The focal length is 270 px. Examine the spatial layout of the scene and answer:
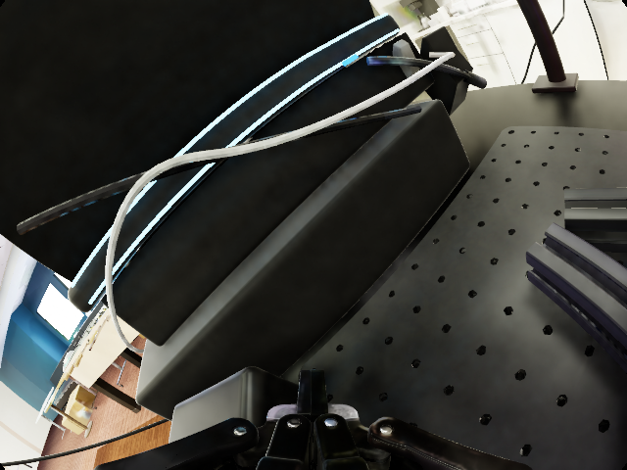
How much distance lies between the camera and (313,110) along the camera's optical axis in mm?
189

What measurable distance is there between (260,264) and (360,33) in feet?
0.665

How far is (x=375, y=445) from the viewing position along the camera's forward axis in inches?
2.61

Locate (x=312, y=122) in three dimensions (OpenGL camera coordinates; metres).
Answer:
(-0.001, 0.085, -0.191)

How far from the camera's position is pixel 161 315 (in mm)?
177

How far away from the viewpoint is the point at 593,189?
0.277ft

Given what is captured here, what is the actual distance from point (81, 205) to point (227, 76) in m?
0.131

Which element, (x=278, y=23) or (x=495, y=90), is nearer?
(x=278, y=23)

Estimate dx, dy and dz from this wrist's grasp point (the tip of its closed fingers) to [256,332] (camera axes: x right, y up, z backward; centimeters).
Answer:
(-3.9, 0.9, -5.2)

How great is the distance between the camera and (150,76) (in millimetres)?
129

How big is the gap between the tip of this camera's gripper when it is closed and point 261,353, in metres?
0.069

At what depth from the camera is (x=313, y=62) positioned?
0.170 m

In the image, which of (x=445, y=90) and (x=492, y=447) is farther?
(x=445, y=90)

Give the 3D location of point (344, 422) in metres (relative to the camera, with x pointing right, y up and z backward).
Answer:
(0.011, -0.064, -0.076)

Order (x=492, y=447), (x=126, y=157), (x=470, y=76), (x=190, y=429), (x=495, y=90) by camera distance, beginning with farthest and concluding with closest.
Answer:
(x=495, y=90) > (x=470, y=76) > (x=126, y=157) > (x=190, y=429) > (x=492, y=447)

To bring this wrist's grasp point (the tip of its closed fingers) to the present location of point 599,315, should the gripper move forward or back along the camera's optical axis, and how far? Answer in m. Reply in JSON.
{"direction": "back", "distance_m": 0.064}

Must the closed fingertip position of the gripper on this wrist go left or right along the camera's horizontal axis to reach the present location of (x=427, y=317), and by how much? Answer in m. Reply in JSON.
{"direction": "right", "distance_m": 0.067}

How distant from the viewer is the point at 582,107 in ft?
0.513

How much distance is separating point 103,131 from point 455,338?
0.803 feet

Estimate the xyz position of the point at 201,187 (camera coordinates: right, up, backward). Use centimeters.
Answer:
(-7.7, 3.3, -17.1)

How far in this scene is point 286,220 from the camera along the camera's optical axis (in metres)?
0.202

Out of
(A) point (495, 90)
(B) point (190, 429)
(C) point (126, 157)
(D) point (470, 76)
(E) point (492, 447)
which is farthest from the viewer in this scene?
(A) point (495, 90)

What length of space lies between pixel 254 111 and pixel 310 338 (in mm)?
169

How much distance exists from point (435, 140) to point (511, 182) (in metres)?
0.073

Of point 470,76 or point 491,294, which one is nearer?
point 491,294

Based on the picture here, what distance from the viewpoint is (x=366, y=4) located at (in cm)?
18.6

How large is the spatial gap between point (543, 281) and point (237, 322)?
0.181 meters
